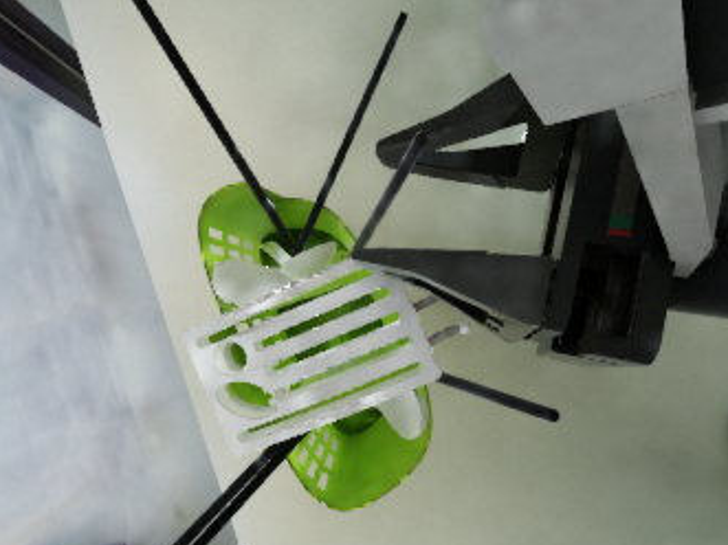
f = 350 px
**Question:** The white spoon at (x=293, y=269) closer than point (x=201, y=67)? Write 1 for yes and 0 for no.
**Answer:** 1

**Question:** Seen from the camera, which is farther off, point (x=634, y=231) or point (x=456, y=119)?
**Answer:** Point (x=456, y=119)

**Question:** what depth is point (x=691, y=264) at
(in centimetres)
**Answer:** Approx. 9.9 centimeters

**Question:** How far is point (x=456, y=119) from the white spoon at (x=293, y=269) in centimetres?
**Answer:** Approx. 13.1 centimeters

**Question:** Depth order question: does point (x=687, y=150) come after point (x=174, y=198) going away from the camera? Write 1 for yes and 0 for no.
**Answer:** 0

